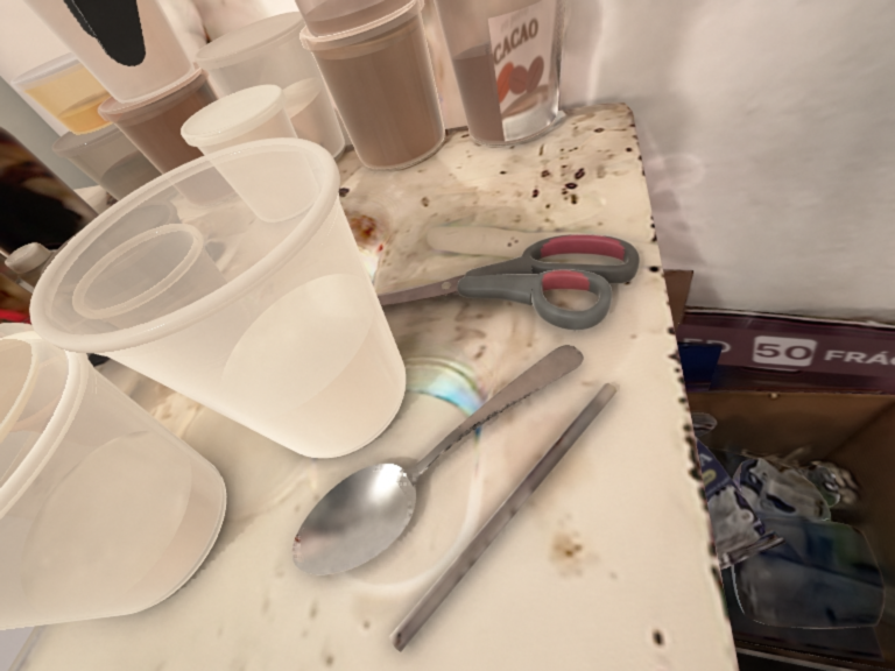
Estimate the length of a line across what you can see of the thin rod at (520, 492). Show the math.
Real span ~ 14.8 cm
Edge pixels: (394, 645), (611, 384)
Apparent span = sqrt((611 - 394)**2 + (645 - 384)**2) = 339 px
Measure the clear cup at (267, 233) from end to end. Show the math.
Real span ~ 10.9 cm
Edge pixels: (194, 400), (308, 141)
Apparent span = sqrt((308 - 194)**2 + (400 - 141)**2) = 283 px
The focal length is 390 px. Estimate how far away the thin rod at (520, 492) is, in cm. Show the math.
Distance from the camera = focal length * real span / apparent span = 390 * 14.8 / 339 = 17.0 cm
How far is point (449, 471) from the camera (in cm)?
19.5
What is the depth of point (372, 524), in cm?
18.6
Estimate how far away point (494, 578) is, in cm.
16.3
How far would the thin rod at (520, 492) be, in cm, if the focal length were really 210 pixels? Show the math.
Distance from the camera = focal length * real span / apparent span = 210 * 14.8 / 339 = 9.2 cm
